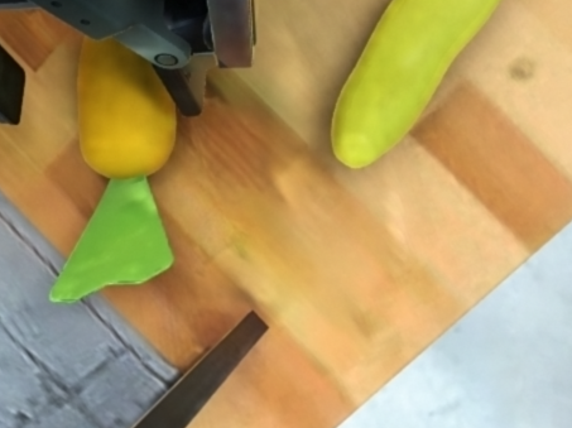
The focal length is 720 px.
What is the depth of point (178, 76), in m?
0.22
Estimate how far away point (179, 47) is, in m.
0.20
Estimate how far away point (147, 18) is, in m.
0.19
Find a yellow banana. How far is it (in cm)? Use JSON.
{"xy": [379, 101], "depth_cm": 24.0}
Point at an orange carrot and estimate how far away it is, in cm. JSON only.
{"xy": [134, 231], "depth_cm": 26.3}
